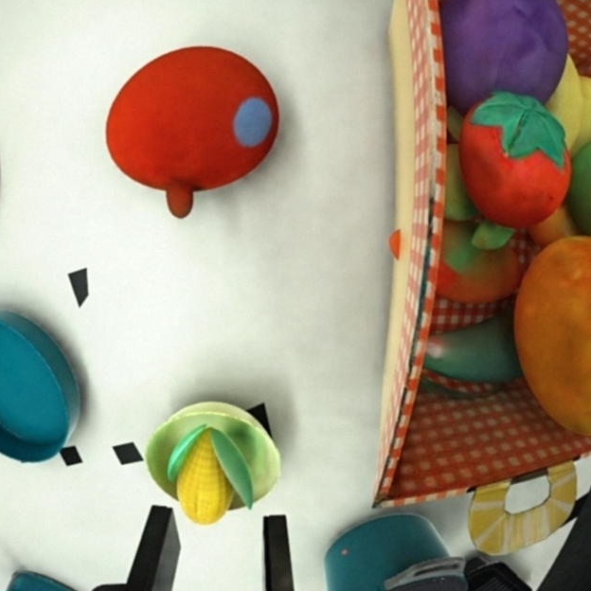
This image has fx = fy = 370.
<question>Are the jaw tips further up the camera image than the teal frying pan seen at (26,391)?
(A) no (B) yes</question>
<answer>A</answer>
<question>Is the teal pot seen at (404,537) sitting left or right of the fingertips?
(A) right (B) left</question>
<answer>A</answer>
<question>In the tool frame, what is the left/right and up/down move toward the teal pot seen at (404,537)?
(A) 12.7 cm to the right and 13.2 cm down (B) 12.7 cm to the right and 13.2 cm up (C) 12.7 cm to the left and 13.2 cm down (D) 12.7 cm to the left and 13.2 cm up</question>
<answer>A</answer>
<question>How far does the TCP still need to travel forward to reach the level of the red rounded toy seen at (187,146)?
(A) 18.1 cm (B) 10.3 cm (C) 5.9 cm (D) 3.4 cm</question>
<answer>C</answer>
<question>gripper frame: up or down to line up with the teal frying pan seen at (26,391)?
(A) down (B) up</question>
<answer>A</answer>
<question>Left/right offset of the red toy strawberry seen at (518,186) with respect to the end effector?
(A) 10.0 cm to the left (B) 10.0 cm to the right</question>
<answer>B</answer>
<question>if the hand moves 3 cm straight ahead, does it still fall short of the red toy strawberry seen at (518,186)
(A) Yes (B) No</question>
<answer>B</answer>
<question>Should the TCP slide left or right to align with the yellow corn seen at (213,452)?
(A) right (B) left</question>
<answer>B</answer>
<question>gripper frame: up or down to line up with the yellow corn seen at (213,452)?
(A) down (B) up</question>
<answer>A</answer>
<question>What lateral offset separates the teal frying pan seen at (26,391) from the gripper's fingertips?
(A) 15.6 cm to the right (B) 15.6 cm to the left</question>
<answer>B</answer>
